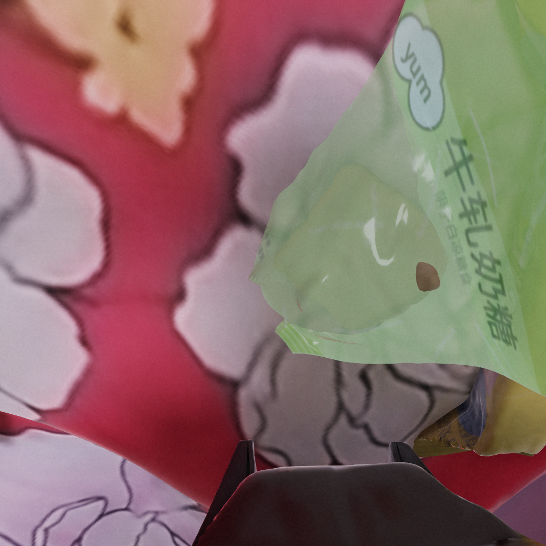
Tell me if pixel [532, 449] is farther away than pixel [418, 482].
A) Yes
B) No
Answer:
A) Yes
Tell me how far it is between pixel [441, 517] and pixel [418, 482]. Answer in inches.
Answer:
0.2in.
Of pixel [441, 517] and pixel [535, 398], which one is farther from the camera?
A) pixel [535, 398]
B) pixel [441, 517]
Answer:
A) pixel [535, 398]
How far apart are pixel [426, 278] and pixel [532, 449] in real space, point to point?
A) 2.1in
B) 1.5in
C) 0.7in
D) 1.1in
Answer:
A) 2.1in
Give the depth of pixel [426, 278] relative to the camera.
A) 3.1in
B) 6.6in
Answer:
A) 3.1in
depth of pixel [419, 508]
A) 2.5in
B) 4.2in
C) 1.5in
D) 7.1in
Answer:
A) 2.5in
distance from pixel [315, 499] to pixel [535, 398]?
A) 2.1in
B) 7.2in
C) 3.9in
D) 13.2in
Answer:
A) 2.1in
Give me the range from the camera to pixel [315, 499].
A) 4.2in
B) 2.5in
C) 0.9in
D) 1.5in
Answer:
B) 2.5in
